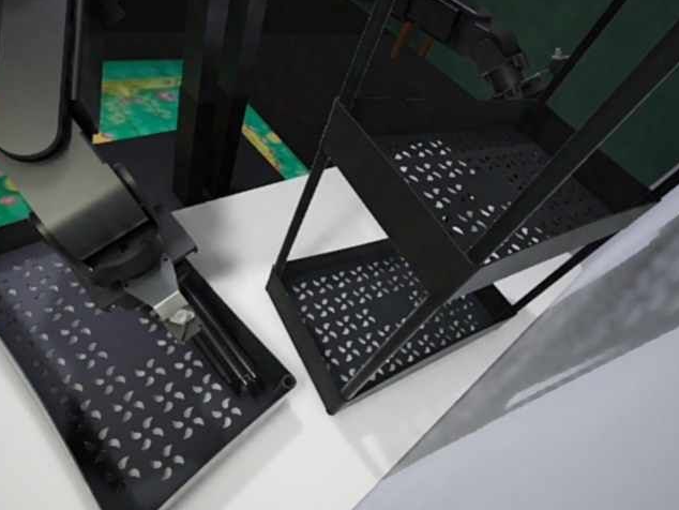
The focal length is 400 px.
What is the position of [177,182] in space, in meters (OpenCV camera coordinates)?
(-0.464, -0.208, 1.137)

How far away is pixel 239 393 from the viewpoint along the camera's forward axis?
17.32 inches

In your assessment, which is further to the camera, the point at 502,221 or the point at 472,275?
the point at 472,275

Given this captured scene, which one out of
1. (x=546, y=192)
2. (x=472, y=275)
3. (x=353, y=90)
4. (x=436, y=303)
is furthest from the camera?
(x=353, y=90)

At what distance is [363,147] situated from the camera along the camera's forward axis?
0.326 meters

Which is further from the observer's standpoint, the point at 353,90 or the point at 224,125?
the point at 224,125

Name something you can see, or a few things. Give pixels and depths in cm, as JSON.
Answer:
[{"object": "dark grey rod", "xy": [217, 347], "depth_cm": 46.0}, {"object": "black perforated tray", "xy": [115, 330], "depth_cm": 44.3}]

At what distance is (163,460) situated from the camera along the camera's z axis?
387 millimetres

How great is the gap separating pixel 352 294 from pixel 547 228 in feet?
0.904

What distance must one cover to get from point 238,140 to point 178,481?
0.896m

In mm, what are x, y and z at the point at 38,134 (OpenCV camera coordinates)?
(-207, -83, 269)

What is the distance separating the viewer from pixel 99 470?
36.5 centimetres

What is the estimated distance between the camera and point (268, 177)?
136.7 centimetres

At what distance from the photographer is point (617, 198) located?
0.482 meters

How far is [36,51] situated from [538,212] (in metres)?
0.461

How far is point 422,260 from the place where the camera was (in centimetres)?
30.0

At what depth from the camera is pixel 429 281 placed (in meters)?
0.298

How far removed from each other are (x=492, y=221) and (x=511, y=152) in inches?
6.38
